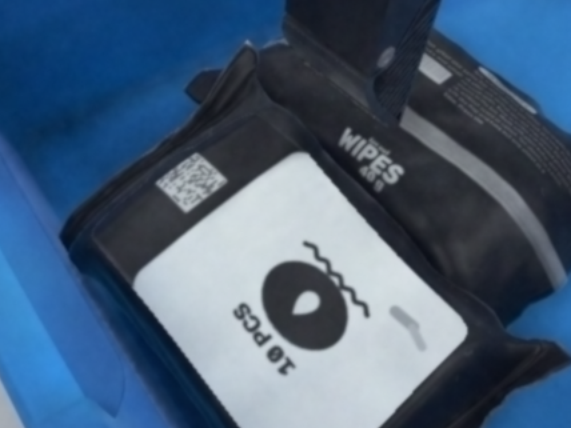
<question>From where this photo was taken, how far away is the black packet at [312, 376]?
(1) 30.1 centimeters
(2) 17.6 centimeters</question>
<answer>(2) 17.6 centimeters</answer>
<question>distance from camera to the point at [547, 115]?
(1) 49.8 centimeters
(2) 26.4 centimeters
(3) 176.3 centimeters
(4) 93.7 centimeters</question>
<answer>(2) 26.4 centimeters</answer>
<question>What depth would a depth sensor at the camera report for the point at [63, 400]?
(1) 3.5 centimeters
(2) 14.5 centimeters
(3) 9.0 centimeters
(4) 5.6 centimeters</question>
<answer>(2) 14.5 centimeters</answer>
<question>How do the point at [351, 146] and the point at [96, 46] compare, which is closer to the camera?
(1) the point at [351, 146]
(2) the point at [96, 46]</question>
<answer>(1) the point at [351, 146]</answer>
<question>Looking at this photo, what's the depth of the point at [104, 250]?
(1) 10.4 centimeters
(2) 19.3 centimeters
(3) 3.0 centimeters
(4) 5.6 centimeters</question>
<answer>(2) 19.3 centimeters</answer>
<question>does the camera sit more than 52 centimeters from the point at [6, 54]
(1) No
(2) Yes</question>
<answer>(1) No</answer>
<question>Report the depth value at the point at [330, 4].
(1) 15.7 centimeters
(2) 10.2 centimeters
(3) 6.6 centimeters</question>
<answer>(1) 15.7 centimeters</answer>
